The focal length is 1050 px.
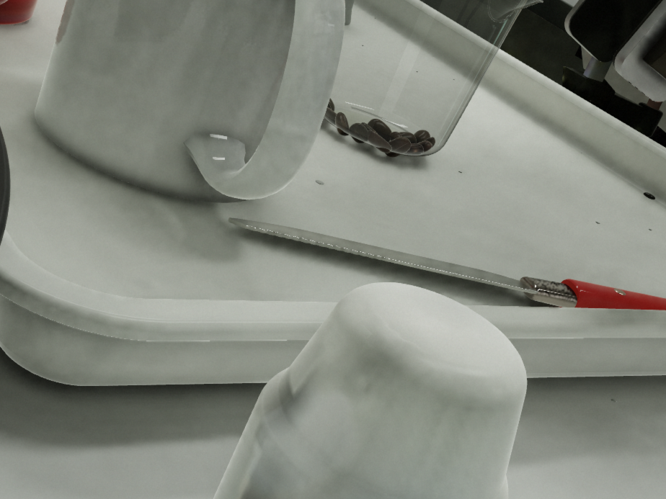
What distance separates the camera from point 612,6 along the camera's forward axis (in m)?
0.345

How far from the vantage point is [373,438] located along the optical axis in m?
0.136

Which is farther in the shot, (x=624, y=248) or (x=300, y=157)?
(x=624, y=248)

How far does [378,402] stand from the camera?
0.444 ft

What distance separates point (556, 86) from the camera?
0.651 metres

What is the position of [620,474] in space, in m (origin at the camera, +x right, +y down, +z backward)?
(0.078, 0.061, -0.286)

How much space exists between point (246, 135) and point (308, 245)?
1.57 inches

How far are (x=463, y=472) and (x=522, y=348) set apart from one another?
0.163 metres

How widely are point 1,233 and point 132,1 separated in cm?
17.2

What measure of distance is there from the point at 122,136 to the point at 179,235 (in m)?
0.038

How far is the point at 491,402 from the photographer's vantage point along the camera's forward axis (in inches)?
5.38

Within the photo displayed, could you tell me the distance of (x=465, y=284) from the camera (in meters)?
0.355

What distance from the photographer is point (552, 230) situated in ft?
1.483

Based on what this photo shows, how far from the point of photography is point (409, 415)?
0.134 meters

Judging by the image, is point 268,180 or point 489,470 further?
point 268,180

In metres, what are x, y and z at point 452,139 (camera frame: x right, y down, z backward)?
(0.060, -0.056, -0.531)

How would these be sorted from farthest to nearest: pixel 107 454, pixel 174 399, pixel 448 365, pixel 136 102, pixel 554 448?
pixel 136 102 > pixel 554 448 > pixel 174 399 > pixel 107 454 > pixel 448 365
